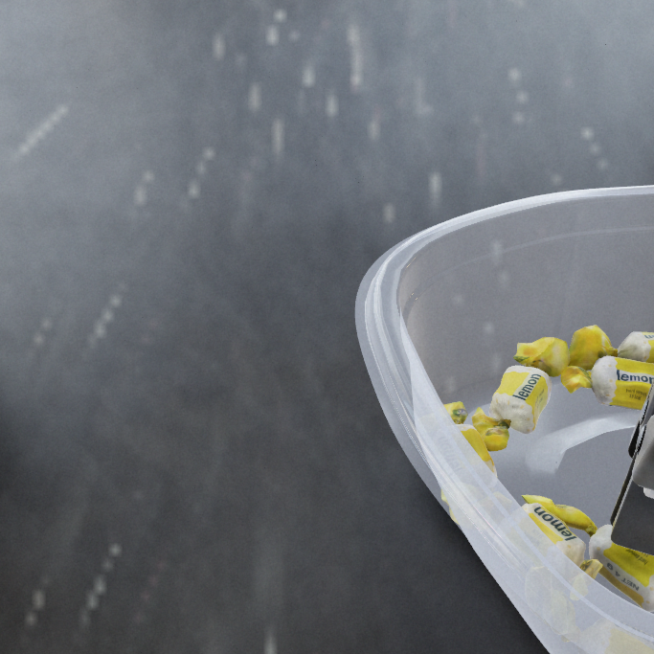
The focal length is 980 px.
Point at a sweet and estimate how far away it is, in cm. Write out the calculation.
Location: (538, 356)
Edges: (501, 379), (544, 407)
Apparent size = √((544 − 501)² + (407 − 379)²) = 51 px
Real size ≈ 1.6 cm
Distance = focal length × real size ÷ apparent size = 980 × 1.6 ÷ 51 = 30.7 cm
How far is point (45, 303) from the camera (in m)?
0.337
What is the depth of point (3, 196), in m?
0.385
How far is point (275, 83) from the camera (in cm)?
48.9
